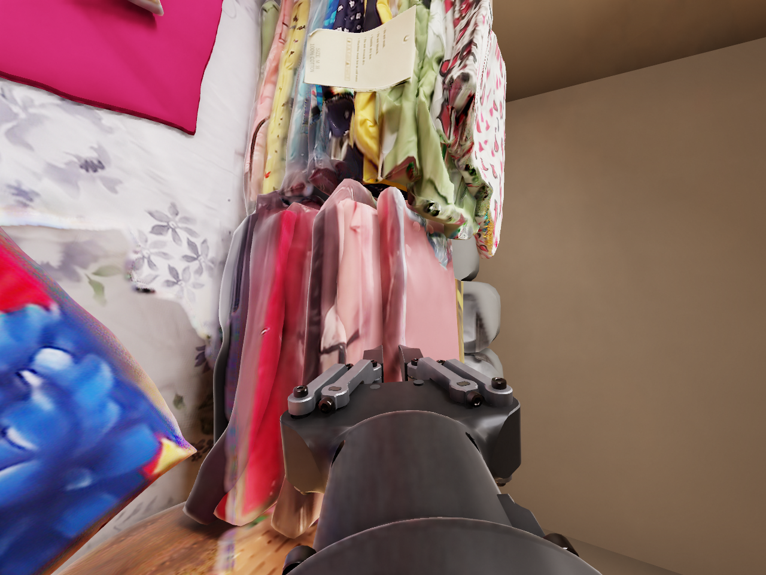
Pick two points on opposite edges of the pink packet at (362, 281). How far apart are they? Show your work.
Actual size ≈ 3.4 cm
Edge pixels: (337, 283), (381, 281)
Apparent size = √((381 - 337)² + (283 - 281)²) = 44 px
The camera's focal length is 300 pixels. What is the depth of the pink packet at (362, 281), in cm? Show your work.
Depth = focal length × actual size / apparent size = 300 × 3.4 / 44 = 23.2 cm
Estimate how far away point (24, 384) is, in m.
0.115
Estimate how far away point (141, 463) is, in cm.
14.5
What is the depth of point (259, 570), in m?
0.196
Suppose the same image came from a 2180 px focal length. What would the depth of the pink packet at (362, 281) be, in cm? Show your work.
Depth = focal length × actual size / apparent size = 2180 × 3.4 / 44 = 168.5 cm
